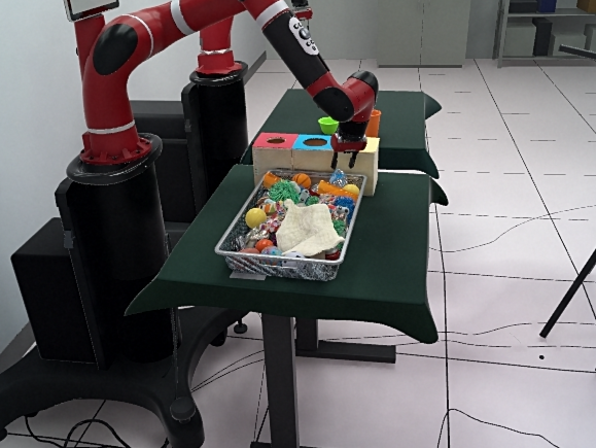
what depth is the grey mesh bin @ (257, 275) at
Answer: 1.51 m
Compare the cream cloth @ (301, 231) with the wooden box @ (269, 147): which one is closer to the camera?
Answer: the cream cloth
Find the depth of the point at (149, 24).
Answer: 1.67 m
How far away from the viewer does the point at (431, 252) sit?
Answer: 2.98 m
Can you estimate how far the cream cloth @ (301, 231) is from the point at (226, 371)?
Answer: 0.93 m
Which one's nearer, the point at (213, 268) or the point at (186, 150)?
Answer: the point at (213, 268)
